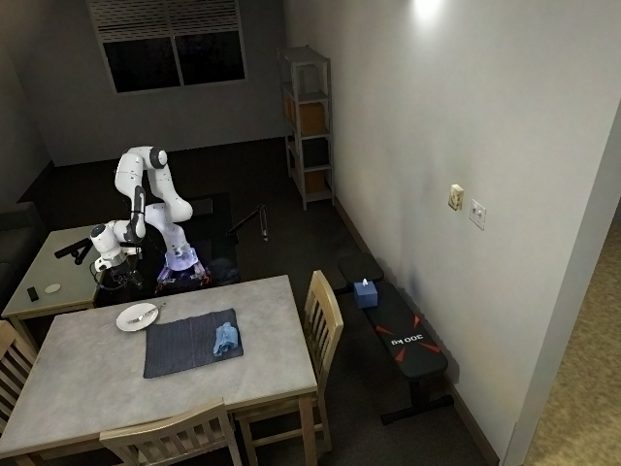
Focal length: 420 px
lens-to-blue cloth located at [226, 336] distance	6ft.
straight-line distance pixel [261, 251] to the chair located at [177, 430]	8ft.
proximity winner pixel [205, 415] vs the white plate located at [127, 316]	Pixel [205, 415].
the dark blue table mat located at [194, 335] depth (from camera)	7ft.
